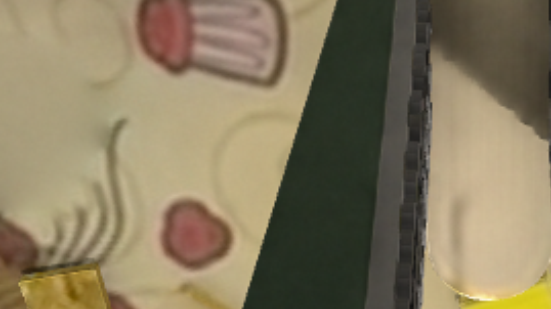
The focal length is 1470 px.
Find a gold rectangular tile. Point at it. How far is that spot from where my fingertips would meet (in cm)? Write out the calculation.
Where the fingertips would meet: pixel (490, 17), depth ≈ 16.8 cm
Gold rectangular tile: pixel (72, 283), depth ≈ 24.8 cm
Ahead = object depth − fingertip depth = 24.8 − 16.8 = 8.0 cm
Right of the fingertips ≈ -7.0 cm
Down from the fingertips ≈ 4.7 cm
Straight-line distance = √(ahead² + right² + down²) = √(8.0² + (-7.0)² + 4.7²) = 11.6 cm
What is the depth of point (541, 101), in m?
0.164
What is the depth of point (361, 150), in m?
0.126
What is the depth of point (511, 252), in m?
0.167
